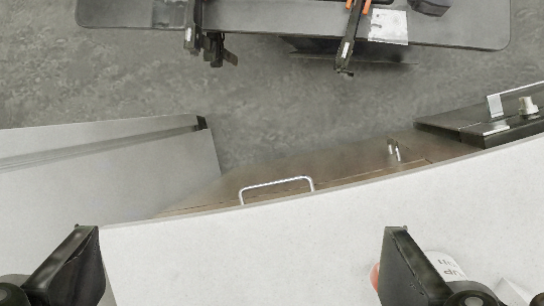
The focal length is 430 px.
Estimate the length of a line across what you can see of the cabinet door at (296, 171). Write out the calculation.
Actual size ≈ 45.1 cm
Edges: (185, 196), (405, 147)
Size in pixels = √((405 - 185)² + (196 - 147)²) = 225 px
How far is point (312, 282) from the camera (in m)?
0.462
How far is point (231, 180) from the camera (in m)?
0.949
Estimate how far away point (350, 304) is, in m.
0.453
